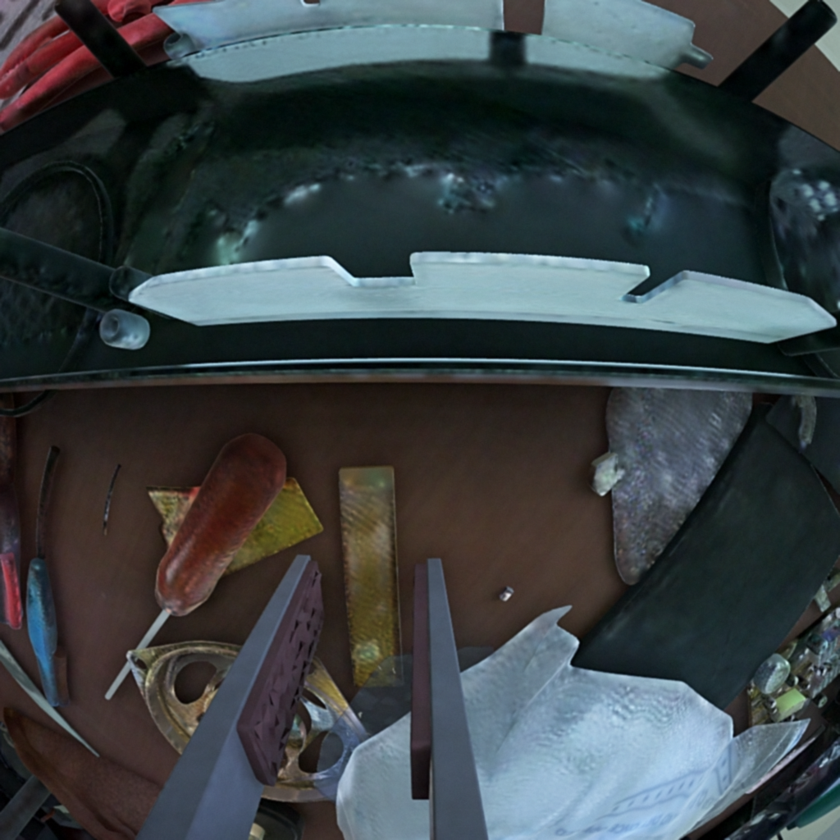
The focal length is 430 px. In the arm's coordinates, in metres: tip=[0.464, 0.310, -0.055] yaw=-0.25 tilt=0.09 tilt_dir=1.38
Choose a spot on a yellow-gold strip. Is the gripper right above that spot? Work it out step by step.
Yellow-gold strip: at (372, 595)
Spot straight below the gripper: (372, 578)
Offset right in the image ≈ -0.001 m
Offset up in the image ≈ -0.005 m
Image right, in the arm's axes = (cos(yaw), sin(yaw)) = (cos(-0.25), sin(-0.25)) = (0.969, -0.247)
Image up, in the arm's axes = (-sin(yaw), cos(yaw)) = (0.247, 0.969)
Move = offset right · image right + offset up · image up = -0.001 · (0.969, -0.247) + (-0.005) · (0.247, 0.969) = (-0.002, -0.005) m
New position = tip + move = (0.464, 0.310) + (-0.002, -0.005) = (0.462, 0.305) m
Distance to move = √((-0.002)² + (-0.005)²) = 0.005 m
Lined up (within 0.02 m)? 0.005 < 0.02, so yes
